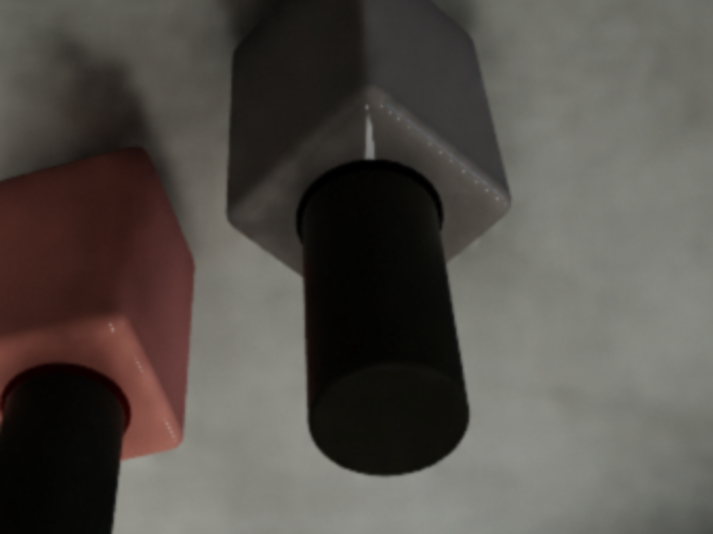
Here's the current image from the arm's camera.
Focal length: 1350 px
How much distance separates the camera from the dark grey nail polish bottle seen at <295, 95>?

~173 mm

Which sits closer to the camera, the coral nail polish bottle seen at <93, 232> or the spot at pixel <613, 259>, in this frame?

the coral nail polish bottle seen at <93, 232>

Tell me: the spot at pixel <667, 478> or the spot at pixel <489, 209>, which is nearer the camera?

the spot at pixel <489, 209>

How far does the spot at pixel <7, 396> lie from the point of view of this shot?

~184 mm

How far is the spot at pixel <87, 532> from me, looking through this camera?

~163 mm

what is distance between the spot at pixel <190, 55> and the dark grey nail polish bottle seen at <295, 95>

~36 mm

